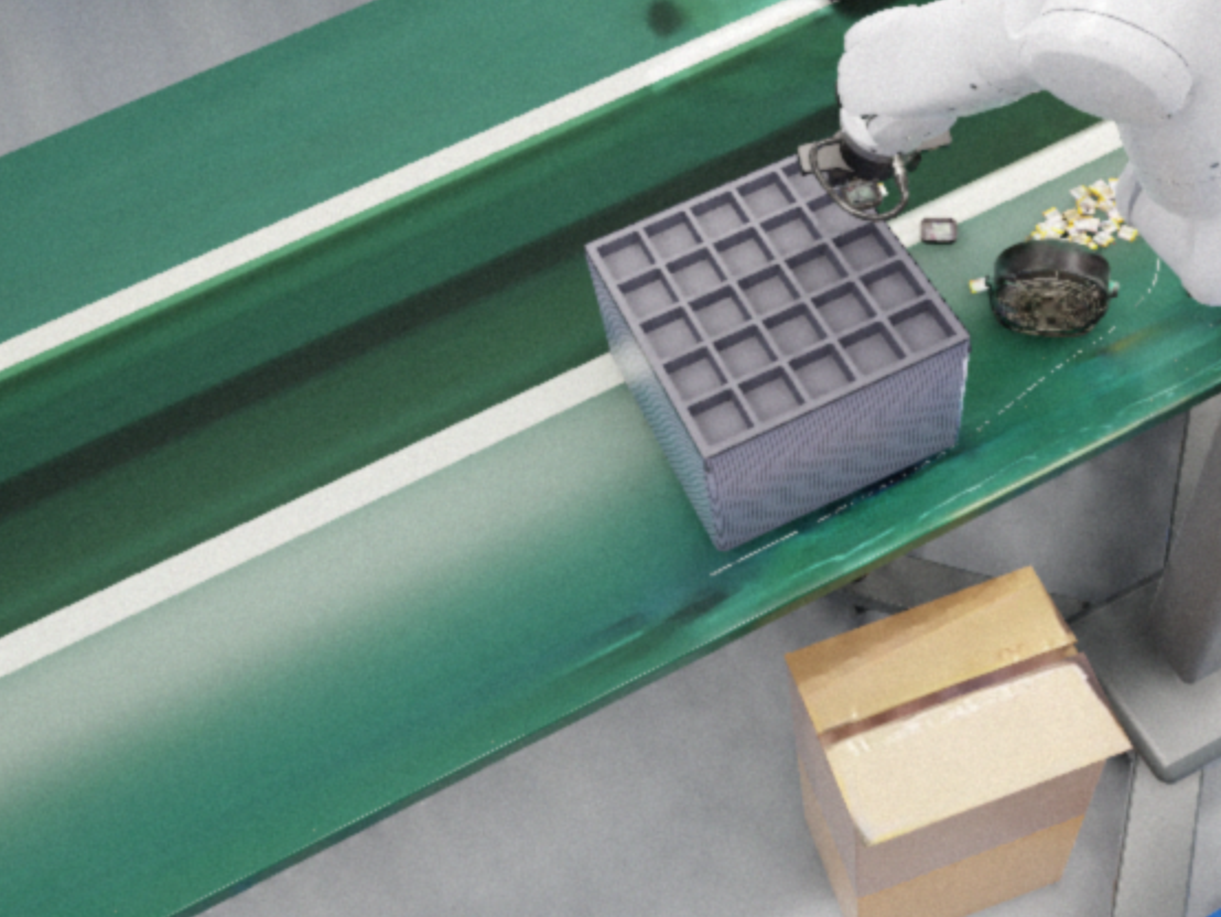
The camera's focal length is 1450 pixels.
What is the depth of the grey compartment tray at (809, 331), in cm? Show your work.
Actual span ≈ 28.6 cm
Edges: (645, 358), (892, 235)
Apparent span = √((892 - 645)² + (358 - 235)²) = 276 px
Depth = focal length × actual span / apparent span = 1450 × 28.6 / 276 = 150.3 cm
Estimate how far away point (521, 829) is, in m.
2.150
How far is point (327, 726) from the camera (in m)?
1.471
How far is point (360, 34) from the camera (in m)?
2.098
